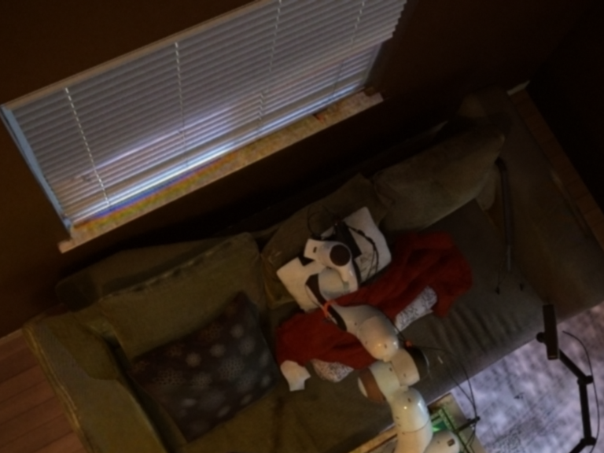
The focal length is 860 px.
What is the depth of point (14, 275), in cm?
301.9
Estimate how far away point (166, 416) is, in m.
3.31
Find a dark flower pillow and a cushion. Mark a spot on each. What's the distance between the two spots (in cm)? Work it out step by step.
Dark flower pillow: at (225, 386), depth ≈ 317.8 cm
Cushion: at (454, 178), depth ≈ 336.7 cm
Difference in the image plane ≈ 116.5 cm
Depth difference = 336.7 - 317.8 = 18.9 cm
Distance = √(difference in the image plane² + depth difference²) = √(116.5² + 18.9²) = 118.0 cm
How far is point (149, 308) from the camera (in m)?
2.99
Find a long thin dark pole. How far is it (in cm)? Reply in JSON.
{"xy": [506, 215], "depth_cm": 354.6}
